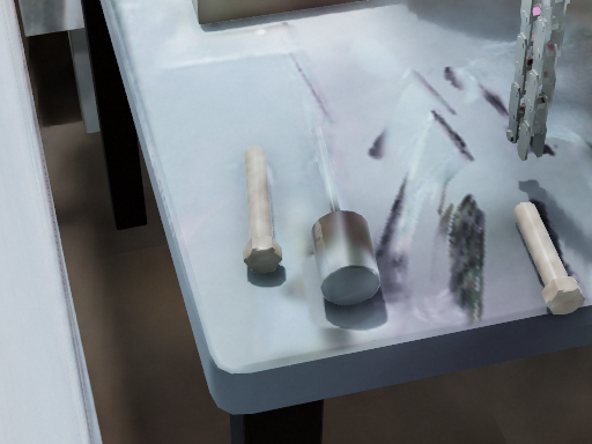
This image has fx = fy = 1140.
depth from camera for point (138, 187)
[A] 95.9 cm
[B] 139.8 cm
[B]
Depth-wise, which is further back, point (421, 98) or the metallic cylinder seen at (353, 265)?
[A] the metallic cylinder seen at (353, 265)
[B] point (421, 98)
[B]
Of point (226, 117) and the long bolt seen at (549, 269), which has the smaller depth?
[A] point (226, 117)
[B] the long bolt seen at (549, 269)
[B]
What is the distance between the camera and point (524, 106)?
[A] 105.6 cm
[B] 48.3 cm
[B]
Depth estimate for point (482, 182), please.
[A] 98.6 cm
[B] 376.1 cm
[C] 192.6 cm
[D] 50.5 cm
[D]
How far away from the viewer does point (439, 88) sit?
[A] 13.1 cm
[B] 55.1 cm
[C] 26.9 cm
[B]
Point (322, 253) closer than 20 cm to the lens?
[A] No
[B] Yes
[A]
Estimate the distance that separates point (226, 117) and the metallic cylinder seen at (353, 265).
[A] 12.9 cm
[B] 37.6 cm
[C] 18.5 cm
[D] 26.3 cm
[A]
